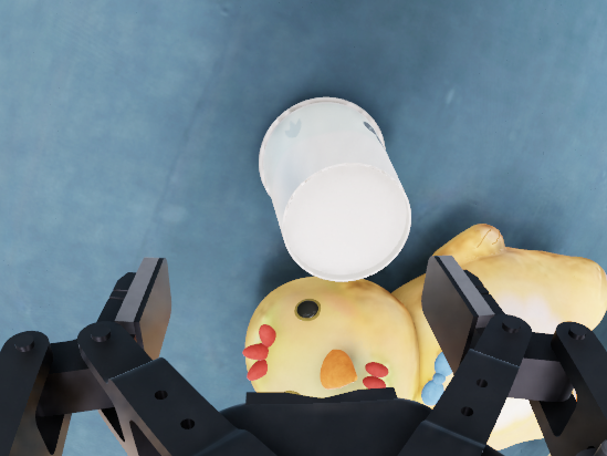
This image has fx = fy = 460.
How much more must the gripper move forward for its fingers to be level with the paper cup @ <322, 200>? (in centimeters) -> ~3.4 cm
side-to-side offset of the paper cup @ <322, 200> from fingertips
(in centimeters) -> 1.1 cm to the right
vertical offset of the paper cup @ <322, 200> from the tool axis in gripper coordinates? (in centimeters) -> 1.3 cm up
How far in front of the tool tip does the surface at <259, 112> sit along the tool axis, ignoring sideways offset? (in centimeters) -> ~11.6 cm
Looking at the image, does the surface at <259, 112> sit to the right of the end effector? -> No
